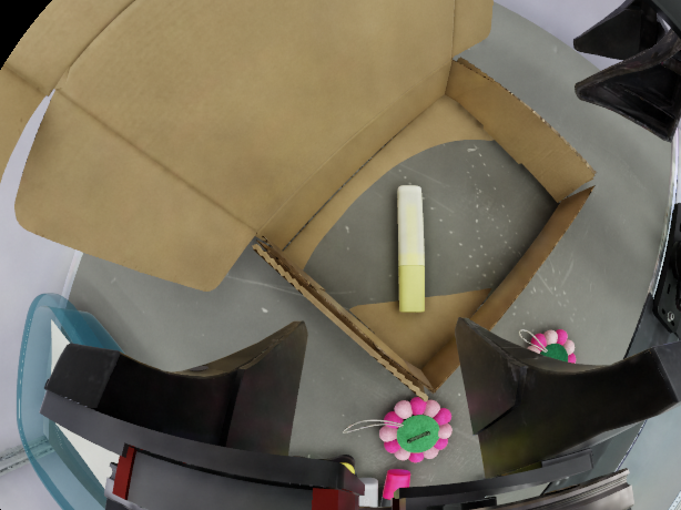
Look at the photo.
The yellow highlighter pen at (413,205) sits 15.5 centimetres from the gripper's fingertips.
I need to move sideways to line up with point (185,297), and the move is 20.5 centimetres left.
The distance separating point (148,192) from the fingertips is 13.6 centimetres.
